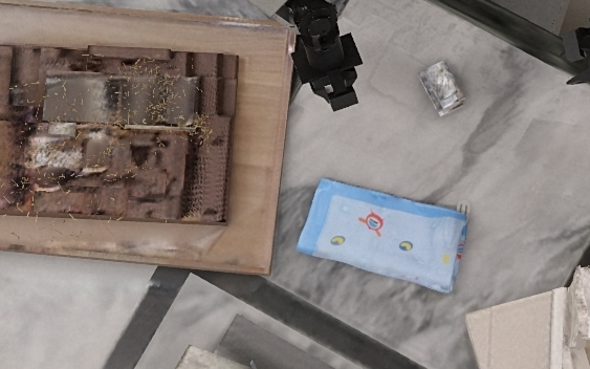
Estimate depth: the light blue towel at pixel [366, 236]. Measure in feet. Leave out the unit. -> 13.9
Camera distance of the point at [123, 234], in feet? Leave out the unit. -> 14.0
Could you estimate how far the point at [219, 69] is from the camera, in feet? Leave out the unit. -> 14.1
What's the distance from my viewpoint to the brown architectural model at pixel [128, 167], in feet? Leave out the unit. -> 13.9
